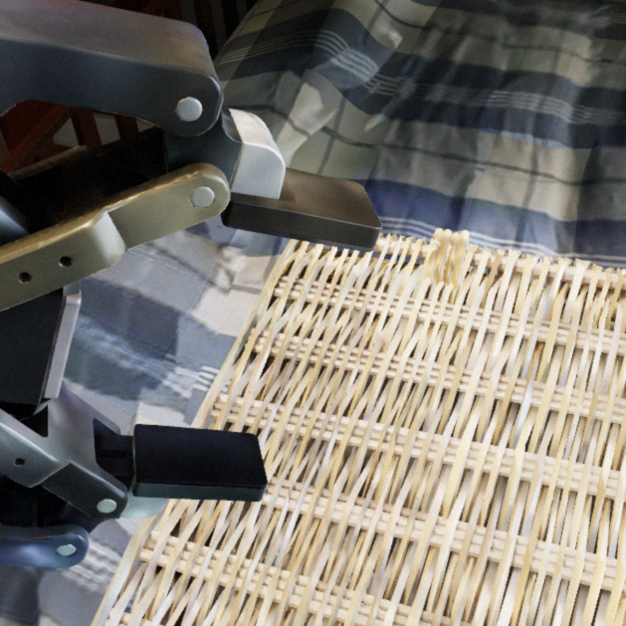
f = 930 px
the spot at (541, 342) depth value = 0.486 meters
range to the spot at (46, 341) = 0.205 meters
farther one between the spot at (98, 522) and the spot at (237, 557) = the spot at (237, 557)
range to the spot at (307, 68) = 1.399 meters
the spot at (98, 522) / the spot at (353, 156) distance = 1.134 meters
